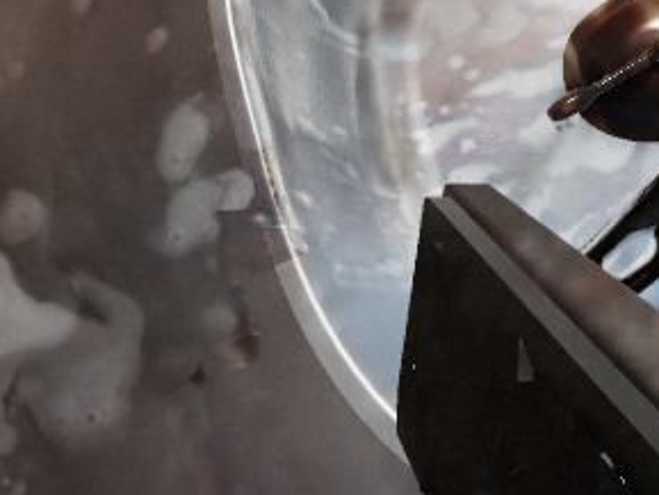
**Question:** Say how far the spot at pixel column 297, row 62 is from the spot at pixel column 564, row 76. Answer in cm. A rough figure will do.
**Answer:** about 13 cm

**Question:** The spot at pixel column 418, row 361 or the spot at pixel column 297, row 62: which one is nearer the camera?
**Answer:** the spot at pixel column 418, row 361

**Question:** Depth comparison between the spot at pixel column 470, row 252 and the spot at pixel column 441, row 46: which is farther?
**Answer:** the spot at pixel column 441, row 46

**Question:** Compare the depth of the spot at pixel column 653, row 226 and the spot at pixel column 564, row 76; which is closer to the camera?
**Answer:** the spot at pixel column 653, row 226

